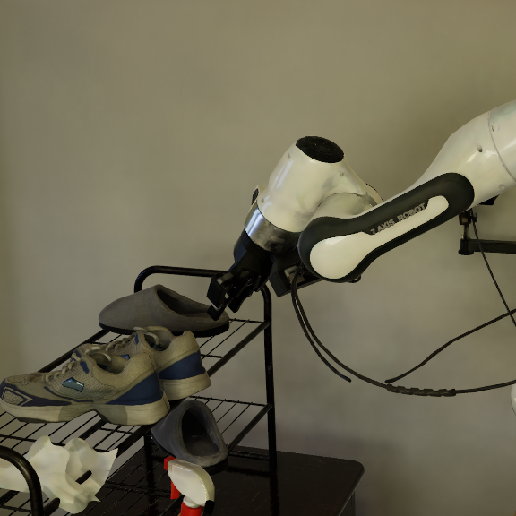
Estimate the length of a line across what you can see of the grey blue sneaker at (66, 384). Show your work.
True span ≈ 26.2 cm
Endpoints: (1, 383), (160, 386)
Span in pixels = √((160 - 1)² + (386 - 383)²) = 159 px
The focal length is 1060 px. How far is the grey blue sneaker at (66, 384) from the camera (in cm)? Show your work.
Depth = focal length · true span / span in pixels = 1060 · 26.2 / 159 = 174.7 cm
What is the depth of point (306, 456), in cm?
222.8
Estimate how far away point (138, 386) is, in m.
1.62
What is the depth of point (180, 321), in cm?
198.1
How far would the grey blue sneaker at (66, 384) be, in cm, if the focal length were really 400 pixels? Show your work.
Depth = focal length · true span / span in pixels = 400 · 26.2 / 159 = 65.9 cm
